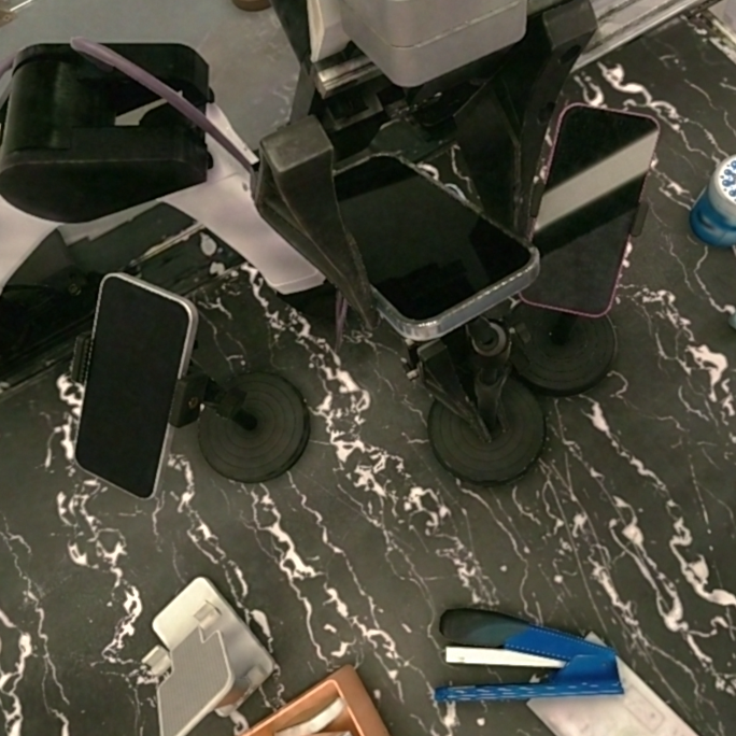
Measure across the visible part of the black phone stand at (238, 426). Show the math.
Physical size ~ 10.7 cm
Edge pixels: (228, 478), (250, 372)
Size in pixels = sqrt((250 - 228)**2 + (478 - 372)**2) = 108 px
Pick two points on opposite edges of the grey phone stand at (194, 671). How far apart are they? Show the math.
Physical size ~ 10.9 cm
Edge pixels: (153, 621), (229, 714)
Size in pixels = sqrt((229 - 153)**2 + (714 - 621)**2) = 120 px
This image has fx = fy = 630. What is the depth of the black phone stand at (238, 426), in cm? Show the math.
Distance from the camera = focal length * physical size / size in pixels = 630 * 10.7 / 108 = 62.4 cm
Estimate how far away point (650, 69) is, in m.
0.731
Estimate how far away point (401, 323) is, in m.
0.277
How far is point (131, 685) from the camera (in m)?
0.569
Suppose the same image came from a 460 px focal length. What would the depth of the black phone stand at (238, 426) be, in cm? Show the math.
Distance from the camera = focal length * physical size / size in pixels = 460 * 10.7 / 108 = 45.6 cm
